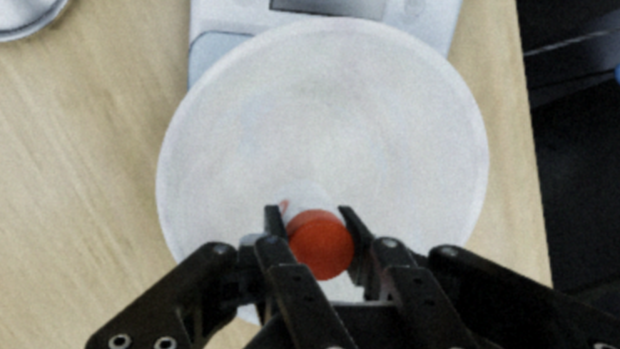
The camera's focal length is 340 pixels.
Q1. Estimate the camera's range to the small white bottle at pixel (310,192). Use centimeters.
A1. about 16.4 centimeters

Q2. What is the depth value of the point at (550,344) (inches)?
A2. about 3.9 inches

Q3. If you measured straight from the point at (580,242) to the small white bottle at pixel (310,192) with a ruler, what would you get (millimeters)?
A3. about 1424 millimeters

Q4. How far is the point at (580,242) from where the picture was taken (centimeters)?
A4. about 130.2 centimeters

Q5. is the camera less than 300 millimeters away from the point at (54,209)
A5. yes

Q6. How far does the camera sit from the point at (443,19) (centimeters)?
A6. about 21.5 centimeters

